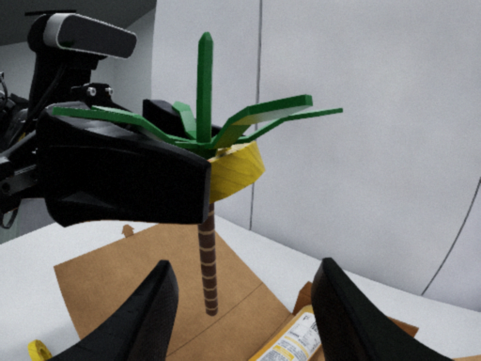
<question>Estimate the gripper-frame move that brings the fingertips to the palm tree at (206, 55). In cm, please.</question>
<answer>Left 1.7 centimeters; up 8.8 centimeters; forward 3.3 centimeters</answer>
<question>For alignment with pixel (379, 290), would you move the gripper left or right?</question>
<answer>Right</answer>
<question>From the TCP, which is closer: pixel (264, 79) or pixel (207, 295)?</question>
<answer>Pixel (207, 295)</answer>
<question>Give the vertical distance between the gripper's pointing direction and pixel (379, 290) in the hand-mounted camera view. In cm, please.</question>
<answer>Down 22.9 centimeters</answer>
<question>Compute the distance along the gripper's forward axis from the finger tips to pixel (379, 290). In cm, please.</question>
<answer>Approx. 13.6 centimeters</answer>
